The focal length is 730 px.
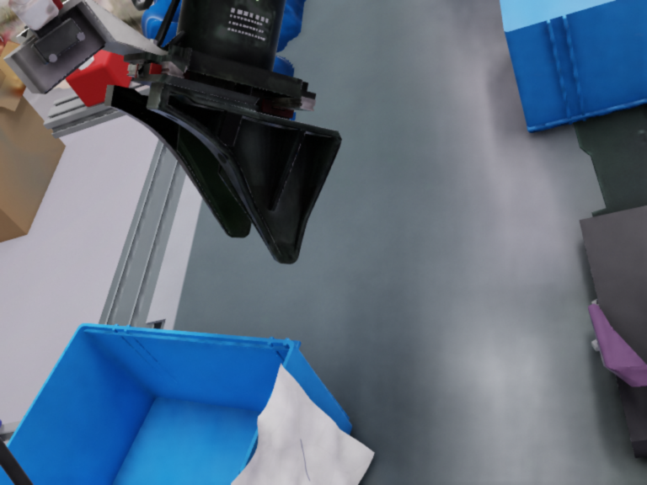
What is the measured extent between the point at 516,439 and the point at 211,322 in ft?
0.981

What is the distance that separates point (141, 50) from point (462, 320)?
311 mm

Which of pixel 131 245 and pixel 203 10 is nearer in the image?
pixel 203 10

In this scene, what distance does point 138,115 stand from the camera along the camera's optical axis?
1.450 ft

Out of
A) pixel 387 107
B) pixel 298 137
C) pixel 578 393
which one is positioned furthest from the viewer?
pixel 387 107

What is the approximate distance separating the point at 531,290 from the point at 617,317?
79 mm

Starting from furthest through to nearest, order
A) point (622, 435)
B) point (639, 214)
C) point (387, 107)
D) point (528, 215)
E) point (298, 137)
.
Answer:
1. point (387, 107)
2. point (528, 215)
3. point (639, 214)
4. point (622, 435)
5. point (298, 137)

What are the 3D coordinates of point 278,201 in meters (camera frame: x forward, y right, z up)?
(0.401, -0.025, 0.022)

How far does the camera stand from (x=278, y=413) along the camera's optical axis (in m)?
0.430

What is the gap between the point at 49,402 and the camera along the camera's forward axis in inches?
20.92

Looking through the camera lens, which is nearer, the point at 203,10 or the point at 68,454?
the point at 203,10

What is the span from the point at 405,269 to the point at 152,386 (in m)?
0.232

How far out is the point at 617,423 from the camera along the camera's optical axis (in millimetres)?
458

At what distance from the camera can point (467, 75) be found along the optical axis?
75.1 centimetres

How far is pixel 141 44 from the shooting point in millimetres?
372

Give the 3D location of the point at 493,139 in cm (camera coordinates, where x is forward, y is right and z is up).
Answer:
(67.3, 15.6, 9.5)

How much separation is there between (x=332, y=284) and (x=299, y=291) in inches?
1.23

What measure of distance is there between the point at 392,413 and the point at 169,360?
0.560ft

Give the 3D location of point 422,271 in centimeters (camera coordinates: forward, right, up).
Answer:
(60.3, 8.2, -2.4)

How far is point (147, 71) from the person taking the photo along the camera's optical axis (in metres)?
0.377

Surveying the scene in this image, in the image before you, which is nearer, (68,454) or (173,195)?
(68,454)

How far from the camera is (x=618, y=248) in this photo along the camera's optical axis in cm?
51.6

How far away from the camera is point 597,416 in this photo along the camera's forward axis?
1.530ft
